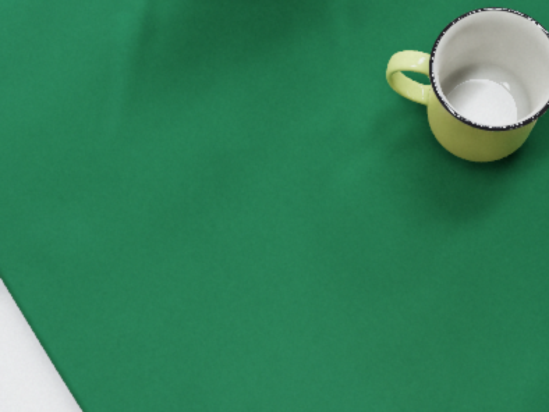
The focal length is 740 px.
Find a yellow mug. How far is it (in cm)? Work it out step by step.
Position in the image: (485, 59)
Edge pixels: (429, 124), (543, 26)
Span in the image = √((543 − 429)² + (124 − 26)²) = 150 px
Real span ≈ 11.1 cm
Distance = focal length × real span / span in the image = 740 × 11.1 / 150 = 54.8 cm
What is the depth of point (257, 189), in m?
0.607
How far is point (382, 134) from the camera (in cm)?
61.3
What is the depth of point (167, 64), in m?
0.632
